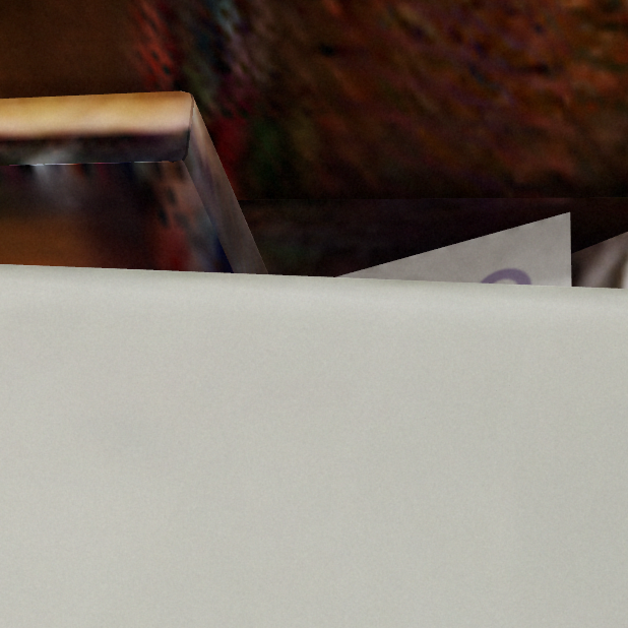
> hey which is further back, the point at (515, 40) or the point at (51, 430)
The point at (515, 40)
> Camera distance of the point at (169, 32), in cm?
37 cm
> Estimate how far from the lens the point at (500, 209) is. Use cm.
39 cm
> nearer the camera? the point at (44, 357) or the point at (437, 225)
The point at (44, 357)
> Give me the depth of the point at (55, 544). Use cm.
19 cm
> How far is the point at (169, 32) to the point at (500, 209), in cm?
7 cm
